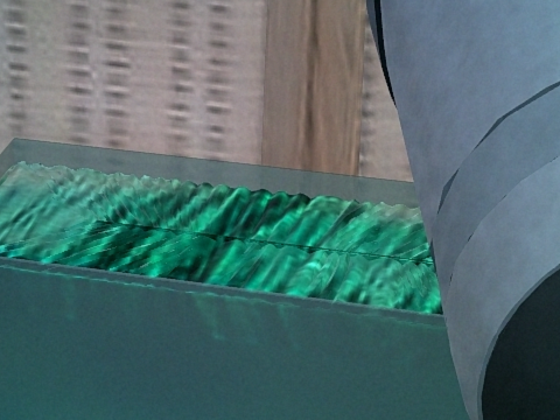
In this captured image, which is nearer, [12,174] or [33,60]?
[12,174]

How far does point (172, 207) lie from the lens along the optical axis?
0.838 metres

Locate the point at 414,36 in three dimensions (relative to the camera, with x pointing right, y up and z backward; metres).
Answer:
(0.030, 0.038, -0.476)

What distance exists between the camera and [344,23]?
1235mm

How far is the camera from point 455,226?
1.427 feet

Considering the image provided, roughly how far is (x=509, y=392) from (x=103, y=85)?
0.918m

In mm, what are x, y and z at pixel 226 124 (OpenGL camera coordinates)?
(-32, 52, -1301)

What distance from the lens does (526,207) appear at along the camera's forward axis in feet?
1.352

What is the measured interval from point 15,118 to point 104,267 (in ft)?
1.805

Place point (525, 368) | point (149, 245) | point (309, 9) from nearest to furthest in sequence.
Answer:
point (525, 368), point (149, 245), point (309, 9)

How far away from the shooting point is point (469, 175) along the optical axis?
433 millimetres

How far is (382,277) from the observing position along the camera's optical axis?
0.797m

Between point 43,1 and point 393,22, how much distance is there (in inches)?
32.56

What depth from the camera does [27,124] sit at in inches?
52.49

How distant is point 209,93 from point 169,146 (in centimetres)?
4.6

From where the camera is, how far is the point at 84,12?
1.288m

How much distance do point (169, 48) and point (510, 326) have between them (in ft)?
2.939

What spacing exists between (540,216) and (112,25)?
35.43 inches

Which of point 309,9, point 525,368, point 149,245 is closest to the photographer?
point 525,368

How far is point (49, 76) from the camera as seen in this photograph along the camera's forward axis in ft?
4.311

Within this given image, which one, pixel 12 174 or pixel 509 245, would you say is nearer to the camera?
pixel 509 245

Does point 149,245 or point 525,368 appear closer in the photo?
point 525,368

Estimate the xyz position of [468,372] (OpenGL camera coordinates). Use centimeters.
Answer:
(3.7, -3.2, -42.1)
